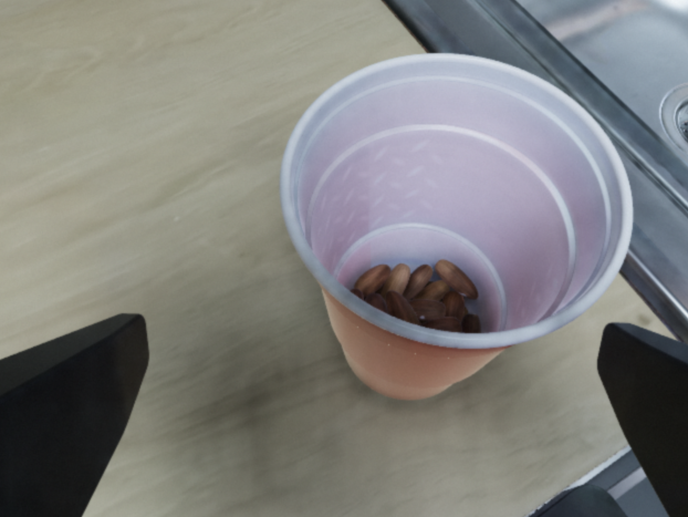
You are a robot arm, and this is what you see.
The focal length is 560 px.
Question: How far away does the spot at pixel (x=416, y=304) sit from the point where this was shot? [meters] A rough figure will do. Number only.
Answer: 0.24

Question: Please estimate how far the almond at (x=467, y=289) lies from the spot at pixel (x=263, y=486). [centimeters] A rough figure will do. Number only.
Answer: 12

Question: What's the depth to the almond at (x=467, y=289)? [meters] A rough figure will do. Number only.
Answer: 0.24

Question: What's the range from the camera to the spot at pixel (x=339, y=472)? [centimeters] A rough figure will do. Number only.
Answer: 23

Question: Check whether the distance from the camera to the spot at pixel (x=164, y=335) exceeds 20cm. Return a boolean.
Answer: True

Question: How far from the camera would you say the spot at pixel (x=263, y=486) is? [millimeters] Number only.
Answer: 229

